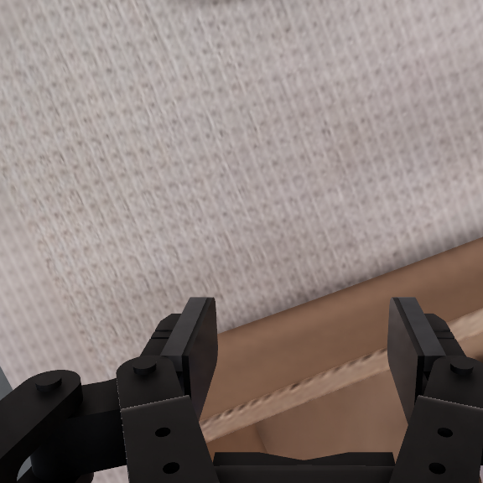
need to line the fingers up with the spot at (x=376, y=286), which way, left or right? right
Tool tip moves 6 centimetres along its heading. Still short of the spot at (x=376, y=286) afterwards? yes
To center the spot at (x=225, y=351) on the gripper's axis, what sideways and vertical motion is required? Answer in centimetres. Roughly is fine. left: 4 centimetres; down: 7 centimetres
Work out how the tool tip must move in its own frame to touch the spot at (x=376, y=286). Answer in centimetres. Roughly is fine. right: 4 centimetres; down: 4 centimetres; forward: 13 centimetres
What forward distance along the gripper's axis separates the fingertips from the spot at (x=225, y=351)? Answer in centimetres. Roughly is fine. 11 centimetres
